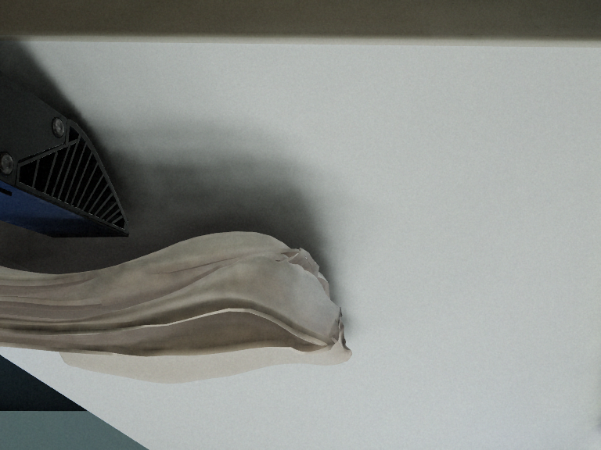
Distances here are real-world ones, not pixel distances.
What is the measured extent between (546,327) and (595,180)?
0.123 m

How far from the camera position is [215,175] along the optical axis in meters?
0.181

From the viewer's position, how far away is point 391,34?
5.24 inches

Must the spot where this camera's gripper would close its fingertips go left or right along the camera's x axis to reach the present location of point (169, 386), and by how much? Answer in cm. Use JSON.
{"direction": "left", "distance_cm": 2.4}

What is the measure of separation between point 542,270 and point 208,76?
0.155 metres

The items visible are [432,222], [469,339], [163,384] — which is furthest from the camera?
[163,384]

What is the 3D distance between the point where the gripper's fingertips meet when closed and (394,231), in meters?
0.111

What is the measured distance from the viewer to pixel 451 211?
0.632 feet

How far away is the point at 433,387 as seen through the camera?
0.369 m

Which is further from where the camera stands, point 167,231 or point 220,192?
point 167,231

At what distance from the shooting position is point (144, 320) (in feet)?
0.520

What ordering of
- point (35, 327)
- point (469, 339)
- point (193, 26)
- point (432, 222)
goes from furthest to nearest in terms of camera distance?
1. point (469, 339)
2. point (432, 222)
3. point (35, 327)
4. point (193, 26)

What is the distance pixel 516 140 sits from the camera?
0.526ft

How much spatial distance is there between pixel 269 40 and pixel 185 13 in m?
0.023

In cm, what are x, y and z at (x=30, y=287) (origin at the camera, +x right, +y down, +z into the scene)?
(-8.5, 2.0, 18.0)

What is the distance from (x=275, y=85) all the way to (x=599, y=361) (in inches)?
10.33

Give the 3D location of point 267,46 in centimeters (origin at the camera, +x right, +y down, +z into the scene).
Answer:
(-0.8, -4.3, 13.6)

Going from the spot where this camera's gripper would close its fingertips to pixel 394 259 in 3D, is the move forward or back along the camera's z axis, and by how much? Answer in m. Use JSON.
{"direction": "forward", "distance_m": 0.035}

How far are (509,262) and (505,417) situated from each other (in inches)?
10.05

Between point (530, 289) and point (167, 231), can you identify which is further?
point (530, 289)

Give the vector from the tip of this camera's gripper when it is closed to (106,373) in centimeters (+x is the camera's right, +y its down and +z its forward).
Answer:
(-3.3, 3.0, 10.6)

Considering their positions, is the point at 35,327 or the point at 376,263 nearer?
the point at 35,327

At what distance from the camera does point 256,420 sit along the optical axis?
0.476 m

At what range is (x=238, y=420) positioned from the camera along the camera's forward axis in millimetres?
479

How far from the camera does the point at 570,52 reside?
0.133m

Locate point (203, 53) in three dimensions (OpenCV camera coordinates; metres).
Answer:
(-0.023, -0.042, 0.139)

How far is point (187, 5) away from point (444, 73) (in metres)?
0.066
